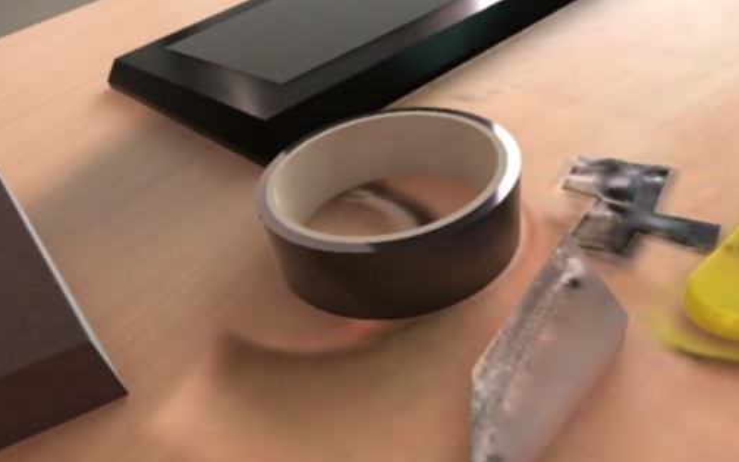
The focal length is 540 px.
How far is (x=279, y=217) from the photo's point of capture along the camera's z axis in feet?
0.556

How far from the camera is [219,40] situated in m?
0.375

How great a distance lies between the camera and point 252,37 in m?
0.365

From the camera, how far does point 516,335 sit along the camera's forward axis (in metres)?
0.138

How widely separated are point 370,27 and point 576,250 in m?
0.229

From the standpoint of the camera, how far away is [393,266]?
0.151m

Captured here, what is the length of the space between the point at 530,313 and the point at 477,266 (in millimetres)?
24

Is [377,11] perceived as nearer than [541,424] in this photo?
No

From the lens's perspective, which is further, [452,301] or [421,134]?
[421,134]

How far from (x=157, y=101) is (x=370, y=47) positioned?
141 mm

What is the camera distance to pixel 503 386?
12.7 centimetres

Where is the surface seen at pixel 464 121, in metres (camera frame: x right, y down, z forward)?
(0.034, -0.041, 0.199)

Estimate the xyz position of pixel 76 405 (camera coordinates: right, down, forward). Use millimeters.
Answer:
(-86, 51, 152)

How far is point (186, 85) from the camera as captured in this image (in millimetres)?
311

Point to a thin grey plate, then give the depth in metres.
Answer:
(563, 354), 0.131 metres

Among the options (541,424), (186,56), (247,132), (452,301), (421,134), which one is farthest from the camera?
(186,56)

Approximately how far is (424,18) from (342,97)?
97mm

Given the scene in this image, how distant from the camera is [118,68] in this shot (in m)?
0.385
